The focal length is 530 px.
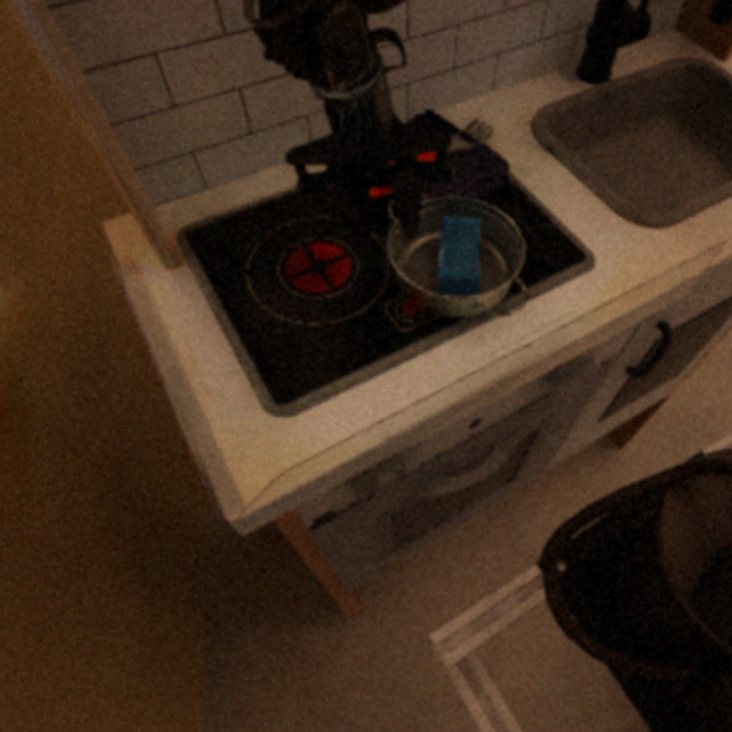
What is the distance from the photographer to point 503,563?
929 millimetres

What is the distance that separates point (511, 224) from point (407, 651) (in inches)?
29.89

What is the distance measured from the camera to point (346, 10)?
26.2cm

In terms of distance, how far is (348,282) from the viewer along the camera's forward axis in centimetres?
41.0

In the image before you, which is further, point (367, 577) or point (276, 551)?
point (276, 551)

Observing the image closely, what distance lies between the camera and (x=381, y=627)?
89.3cm

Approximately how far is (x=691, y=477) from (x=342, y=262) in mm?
287

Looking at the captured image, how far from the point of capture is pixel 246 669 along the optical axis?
88.1 centimetres

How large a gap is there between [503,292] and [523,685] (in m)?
0.753

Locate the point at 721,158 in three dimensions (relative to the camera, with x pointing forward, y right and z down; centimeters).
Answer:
(55.2, 39.7, -22.8)

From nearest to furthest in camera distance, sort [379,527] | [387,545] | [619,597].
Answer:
[619,597] < [379,527] < [387,545]

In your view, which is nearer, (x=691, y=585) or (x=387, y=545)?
(x=691, y=585)

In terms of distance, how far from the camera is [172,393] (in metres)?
0.371

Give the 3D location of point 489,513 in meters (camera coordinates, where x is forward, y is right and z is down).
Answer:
(0.980, 0.247, 0.285)

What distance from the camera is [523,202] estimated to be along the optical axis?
445mm

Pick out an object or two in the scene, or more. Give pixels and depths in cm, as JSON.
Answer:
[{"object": "blue block", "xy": [467, 236], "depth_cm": 39.3}, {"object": "toy kitchen door", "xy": [641, 373], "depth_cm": 52.9}, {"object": "toy oven door", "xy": [461, 493], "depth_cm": 60.0}]

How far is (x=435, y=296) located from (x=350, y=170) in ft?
0.310

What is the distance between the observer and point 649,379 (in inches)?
25.29
